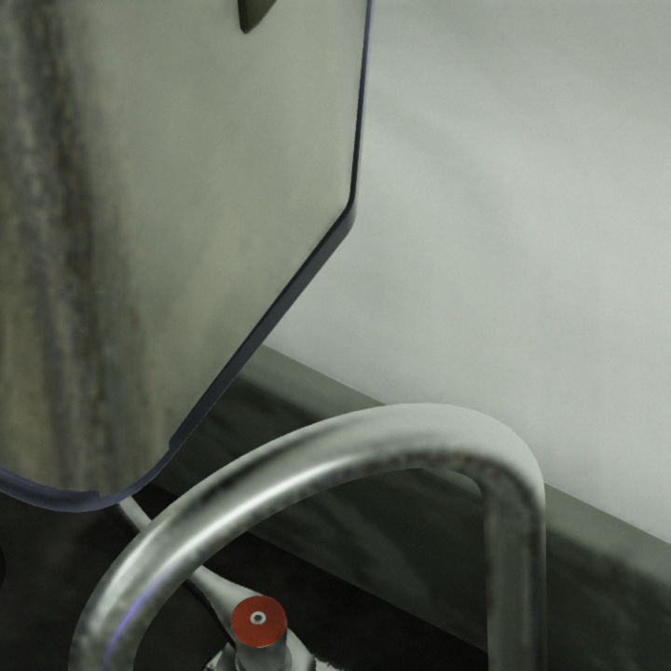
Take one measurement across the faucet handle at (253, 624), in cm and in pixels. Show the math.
True size ≈ 3.8 cm
Opposite edges: (214, 573), (283, 663)
Size in the image = √((283 - 214)² + (663 - 573)²) = 113 px
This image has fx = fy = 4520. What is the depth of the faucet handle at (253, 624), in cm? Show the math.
Distance = focal length · true size / size in the image = 4520 · 3.8 / 113 = 152.0 cm
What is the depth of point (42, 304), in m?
1.126
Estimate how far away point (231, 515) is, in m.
1.236
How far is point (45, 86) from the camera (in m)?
1.056
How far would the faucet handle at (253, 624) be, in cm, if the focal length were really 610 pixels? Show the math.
Distance = focal length · true size / size in the image = 610 · 3.8 / 113 = 20.5 cm
